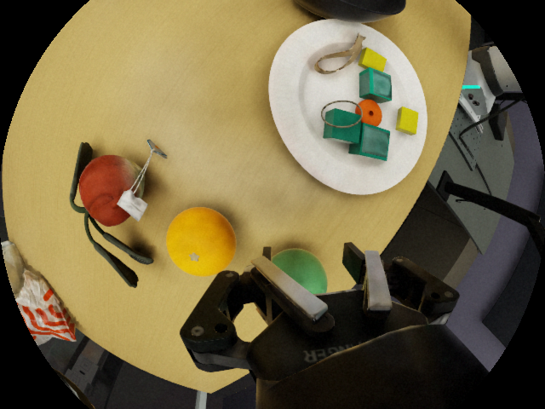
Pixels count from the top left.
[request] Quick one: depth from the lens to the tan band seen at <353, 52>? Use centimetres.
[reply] 15.9 cm
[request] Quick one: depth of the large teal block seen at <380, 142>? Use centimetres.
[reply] 18.1 cm
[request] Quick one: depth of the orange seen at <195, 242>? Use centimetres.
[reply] 16.2 cm
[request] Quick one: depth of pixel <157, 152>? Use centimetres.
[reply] 17.7 cm
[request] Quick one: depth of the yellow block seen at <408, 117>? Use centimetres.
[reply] 18.1 cm
